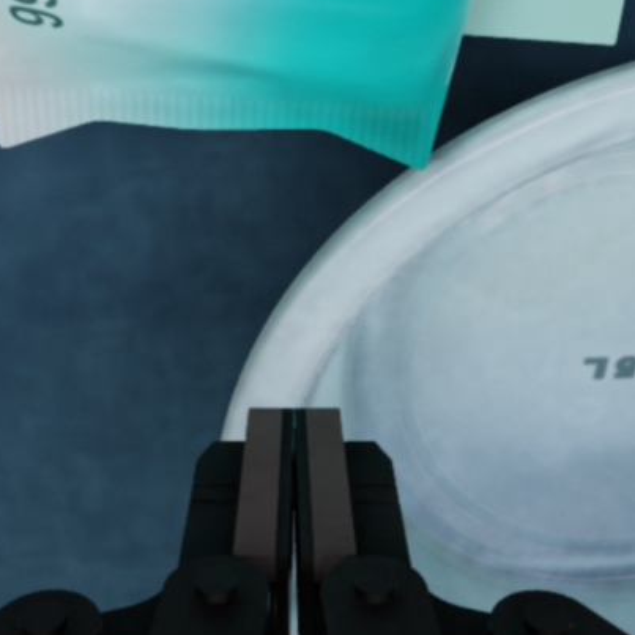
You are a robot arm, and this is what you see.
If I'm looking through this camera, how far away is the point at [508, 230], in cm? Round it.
34

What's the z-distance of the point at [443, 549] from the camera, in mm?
392

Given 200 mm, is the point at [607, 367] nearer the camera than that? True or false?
false

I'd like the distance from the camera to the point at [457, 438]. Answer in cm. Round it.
37

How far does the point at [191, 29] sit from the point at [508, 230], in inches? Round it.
7

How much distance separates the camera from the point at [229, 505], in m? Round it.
0.14

